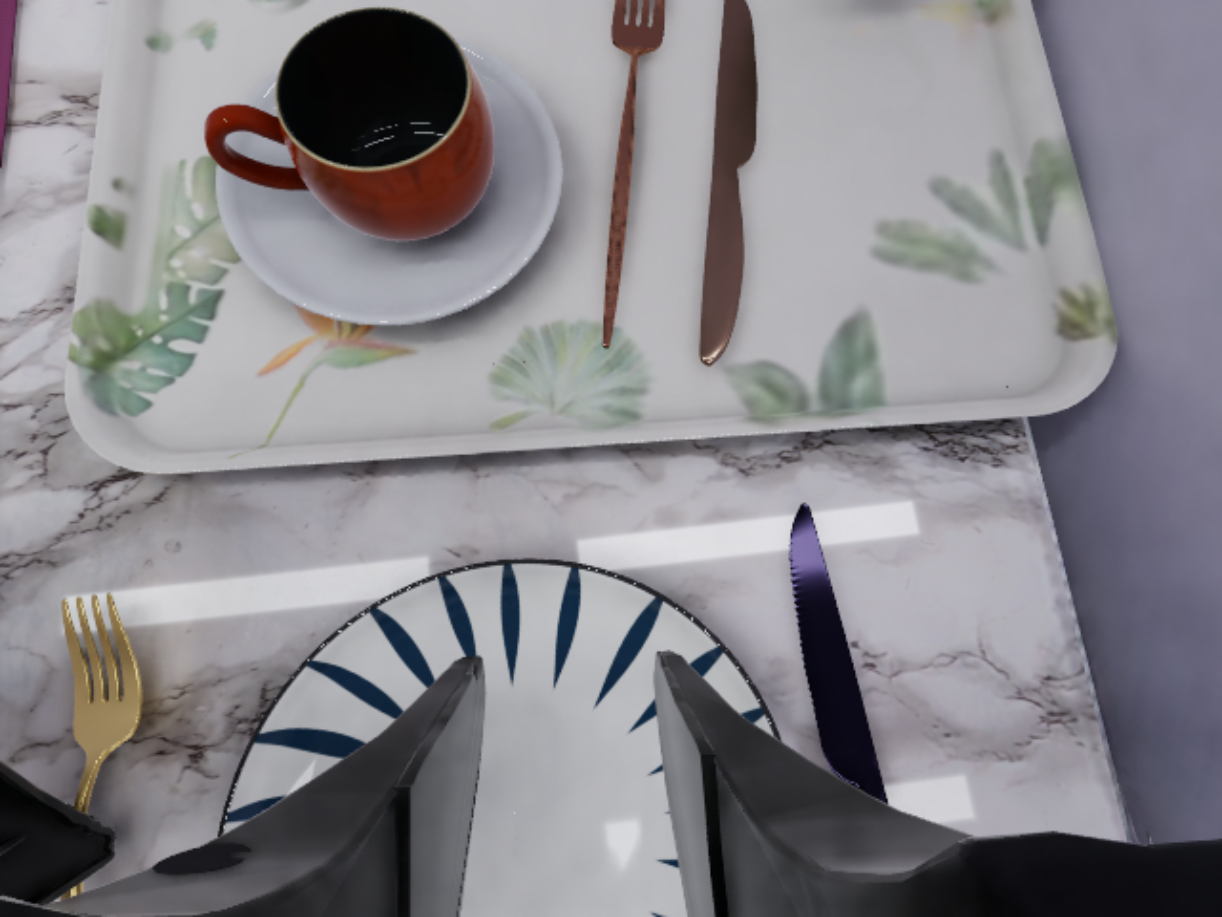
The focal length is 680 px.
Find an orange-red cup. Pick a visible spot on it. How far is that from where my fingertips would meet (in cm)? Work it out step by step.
Where the fingertips would meet: at (568, 640), depth: about 13.5 cm
Orange-red cup: at (398, 94), depth: about 30.7 cm
Forward = object depth - fingertip depth = 30.7 - 13.5 = 17.2 cm
Right of the fingertips: about -8.8 cm
Down from the fingertips: about -20.1 cm
Distance = sqrt(forward^2 + right^2 + down^2) = sqrt(17.2^2 + (-8.8)^2 + (-20.1)^2) = 27.9 cm
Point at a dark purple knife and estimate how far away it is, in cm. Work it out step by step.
Position in the image: (831, 667)
Edges: (803, 663), (849, 652)
Size in pixels = sqrt((849 - 803)^2 + (663 - 652)^2) = 47 px
Physical size: about 1.9 cm
Depth = focal length * physical size / size in pixels = 680 * 1.9 / 47 = 27.5 cm
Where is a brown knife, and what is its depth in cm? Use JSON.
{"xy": [743, 81], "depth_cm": 34.1}
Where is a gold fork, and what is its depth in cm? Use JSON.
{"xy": [102, 730], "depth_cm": 25.8}
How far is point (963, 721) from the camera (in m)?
0.277
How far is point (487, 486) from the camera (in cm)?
29.7
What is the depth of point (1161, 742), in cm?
29.2
